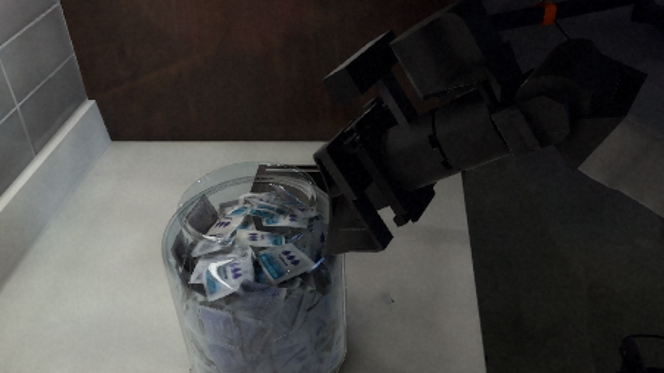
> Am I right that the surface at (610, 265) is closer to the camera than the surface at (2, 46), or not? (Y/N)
N
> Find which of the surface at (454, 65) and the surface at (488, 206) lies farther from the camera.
the surface at (488, 206)
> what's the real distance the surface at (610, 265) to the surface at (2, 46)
195.1 cm
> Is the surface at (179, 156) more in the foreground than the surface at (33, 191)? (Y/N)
N
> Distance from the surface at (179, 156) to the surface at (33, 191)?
29.5 cm
